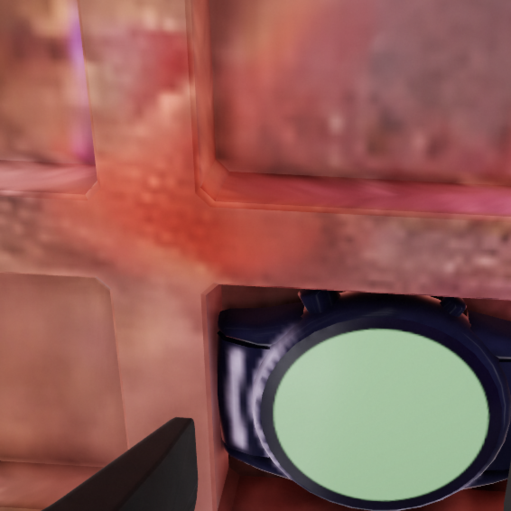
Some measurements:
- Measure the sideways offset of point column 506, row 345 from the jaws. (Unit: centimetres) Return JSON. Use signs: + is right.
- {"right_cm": 2.3}
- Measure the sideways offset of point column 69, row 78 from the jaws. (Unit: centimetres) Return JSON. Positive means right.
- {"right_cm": -4.3}
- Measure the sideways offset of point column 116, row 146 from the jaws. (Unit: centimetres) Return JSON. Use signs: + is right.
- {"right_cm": -3.3}
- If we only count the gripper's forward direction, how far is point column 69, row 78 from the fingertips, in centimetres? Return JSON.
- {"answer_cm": 2.3}
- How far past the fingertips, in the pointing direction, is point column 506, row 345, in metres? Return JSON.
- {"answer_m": 0.014}
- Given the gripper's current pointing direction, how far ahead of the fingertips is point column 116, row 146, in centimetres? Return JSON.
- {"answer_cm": 1.1}
